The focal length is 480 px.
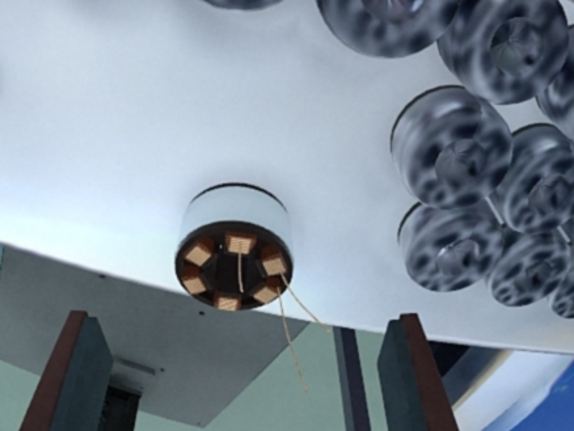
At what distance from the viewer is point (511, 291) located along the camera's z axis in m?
0.163

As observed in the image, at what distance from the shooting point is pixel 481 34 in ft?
0.343

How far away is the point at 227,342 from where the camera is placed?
0.894 meters

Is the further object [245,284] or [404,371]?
[245,284]

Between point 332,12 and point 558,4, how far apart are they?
59mm

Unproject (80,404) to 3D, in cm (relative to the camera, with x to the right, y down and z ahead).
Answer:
(-4.6, 4.3, 9.6)

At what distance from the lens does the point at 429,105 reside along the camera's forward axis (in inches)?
4.89

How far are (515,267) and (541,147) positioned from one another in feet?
0.156

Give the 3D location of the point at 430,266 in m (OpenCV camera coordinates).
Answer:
(0.047, 0.017, 0.152)

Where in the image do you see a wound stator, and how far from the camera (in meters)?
[233, 210], 0.133 meters

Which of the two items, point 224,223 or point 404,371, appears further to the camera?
point 224,223

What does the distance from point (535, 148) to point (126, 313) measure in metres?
0.824

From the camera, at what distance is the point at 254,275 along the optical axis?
0.476ft

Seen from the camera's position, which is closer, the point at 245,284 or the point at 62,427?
the point at 62,427

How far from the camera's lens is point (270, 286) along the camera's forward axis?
0.141 meters

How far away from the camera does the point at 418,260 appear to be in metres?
0.150

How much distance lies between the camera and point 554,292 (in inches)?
6.69

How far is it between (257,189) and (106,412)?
36.65 inches
